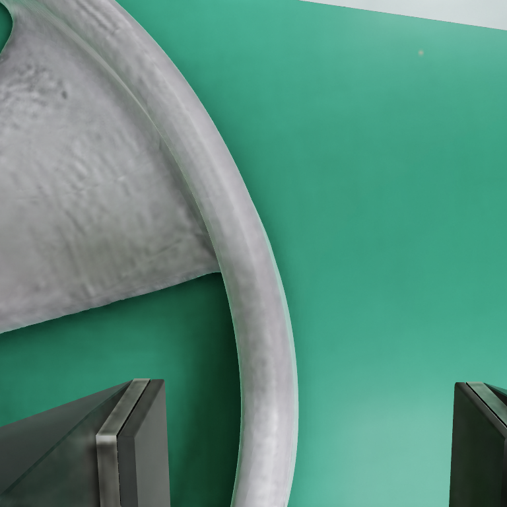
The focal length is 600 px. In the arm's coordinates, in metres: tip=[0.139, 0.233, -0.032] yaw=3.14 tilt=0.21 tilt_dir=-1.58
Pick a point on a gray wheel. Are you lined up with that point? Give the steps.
Gray wheel: pixel (148, 187)
Spot straight below the gripper: (296, 396)
Gap right in the picture ~ -0.043 m
Gap up in the picture ~ 0.059 m
Picture right, in the arm's axes = (cos(yaw), sin(yaw)) = (cos(3.14), sin(3.14)) = (-1.000, 0.002)
Picture up, in the arm's axes = (-sin(yaw), cos(yaw)) = (-0.002, -1.000)
Move = gap right * picture right + gap up * picture up = -0.043 * (-1.000, 0.002) + 0.059 * (-0.002, -1.000) = (0.043, -0.059) m
New position = tip + move = (0.139, 0.233) + (0.043, -0.059) = (0.182, 0.174) m
Distance to move = sqrt(0.043**2 + (-0.059)**2) = 0.073 m
Lined up (within 0.02 m)? 0.073 >= 0.02, so no
